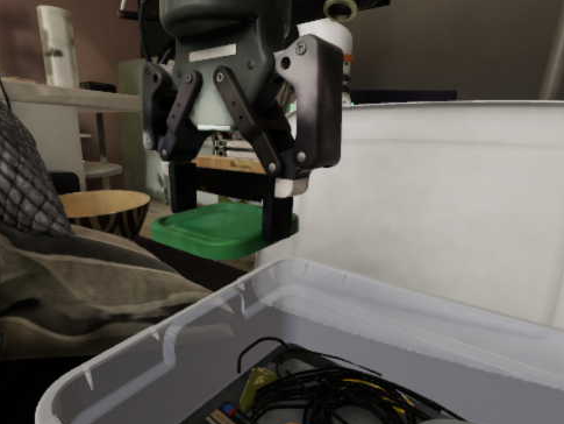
Is the spot at (366, 212) nearer than 300mm to the camera or not? Yes or no?
Answer:
no
The spot at (422, 185) — depth (mm)? Tell me briefly.
Answer:
Approximately 591mm.
What's the camera's distance to the spot at (252, 177) (mm)? Answer in a sentence.
Answer:
It's 773mm away.
Measure how far the spot at (1, 407) and the spot at (252, 177) are from each other. Answer in mm. Answer in a sentence.
Answer:
It's about 589mm.
